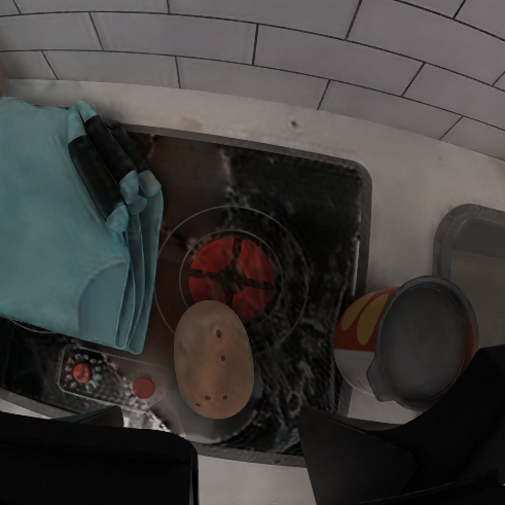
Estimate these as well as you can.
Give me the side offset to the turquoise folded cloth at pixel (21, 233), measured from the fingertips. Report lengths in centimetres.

About 11.6 centimetres to the left.

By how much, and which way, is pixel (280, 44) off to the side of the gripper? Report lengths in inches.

Looks like 1.5 inches to the right.

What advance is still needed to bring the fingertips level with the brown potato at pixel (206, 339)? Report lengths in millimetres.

42 millimetres in the pointing direction.

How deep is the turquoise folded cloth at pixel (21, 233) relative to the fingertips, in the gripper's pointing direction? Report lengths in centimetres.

9.2 centimetres in the pointing direction.

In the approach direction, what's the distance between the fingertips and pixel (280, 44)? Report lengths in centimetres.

12.5 centimetres or so.

